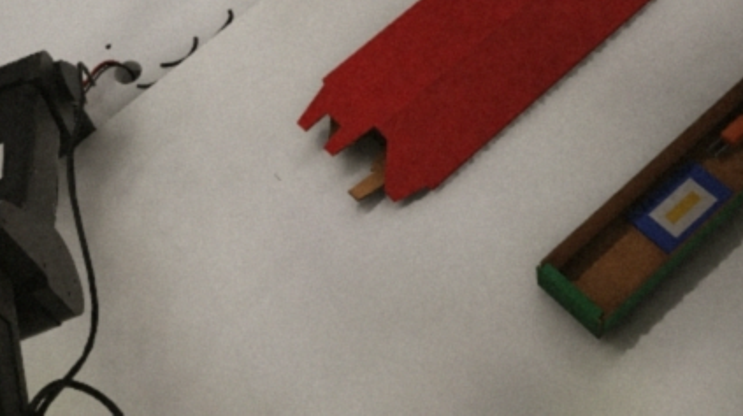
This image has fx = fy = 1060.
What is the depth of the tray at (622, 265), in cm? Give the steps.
True span ≈ 6.4 cm
Opposite edges: (644, 168), (707, 236)
Apparent span = sqrt((707 - 644)^2 + (236 - 168)^2) = 93 px
Distance from the camera = focal length * true span / apparent span = 1060 * 6.4 / 93 = 72.9 cm
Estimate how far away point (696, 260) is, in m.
0.756
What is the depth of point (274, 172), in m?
0.853
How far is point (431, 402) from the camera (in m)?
0.734
